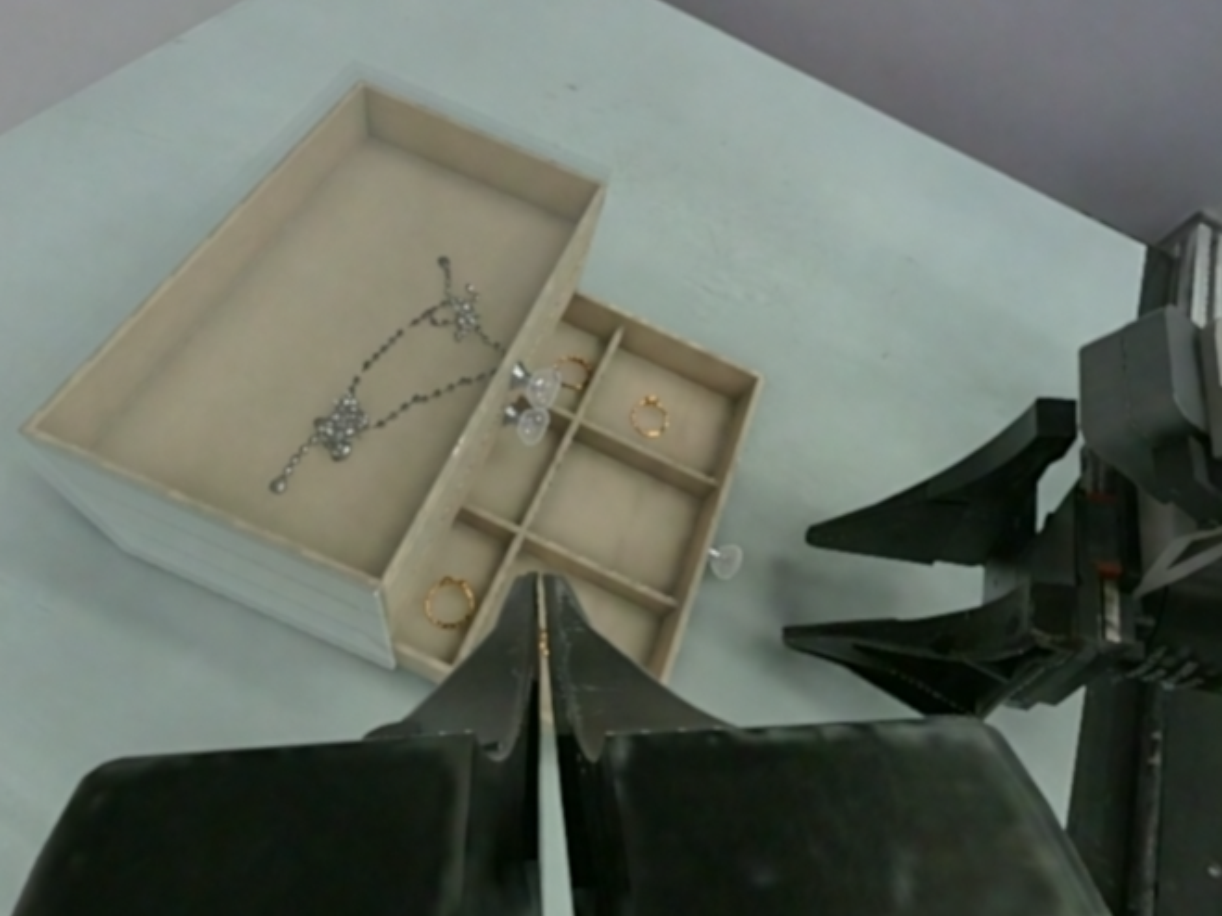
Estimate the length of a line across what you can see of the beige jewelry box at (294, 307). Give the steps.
Real span ≈ 24.6 cm
Edges: (176, 573), (397, 78)
Apparent span = √((397 - 176)² + (573 - 78)²) = 542 px
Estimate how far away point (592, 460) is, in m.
0.351
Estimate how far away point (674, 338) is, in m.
0.366
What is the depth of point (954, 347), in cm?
44.6
